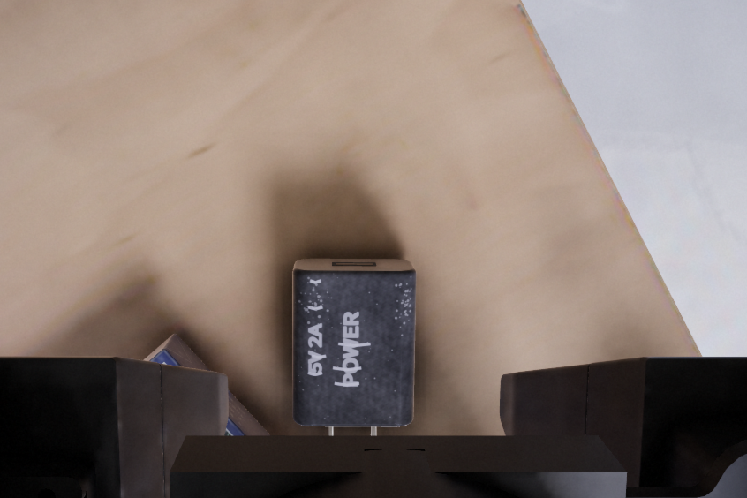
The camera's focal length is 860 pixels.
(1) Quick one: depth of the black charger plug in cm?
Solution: Around 24 centimetres.
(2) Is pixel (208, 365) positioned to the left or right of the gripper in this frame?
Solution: Left.
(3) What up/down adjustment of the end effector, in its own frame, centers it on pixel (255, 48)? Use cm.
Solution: Up 8 centimetres.
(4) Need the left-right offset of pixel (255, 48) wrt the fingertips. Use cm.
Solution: Left 3 centimetres.
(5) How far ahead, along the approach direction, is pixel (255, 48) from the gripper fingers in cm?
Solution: Around 7 centimetres.
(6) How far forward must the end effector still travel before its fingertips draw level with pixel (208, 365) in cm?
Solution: Around 6 centimetres.
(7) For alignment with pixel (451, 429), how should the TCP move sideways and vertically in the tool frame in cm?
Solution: Right 3 centimetres, then down 3 centimetres.
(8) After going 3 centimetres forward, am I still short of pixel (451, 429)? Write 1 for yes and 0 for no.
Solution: 1
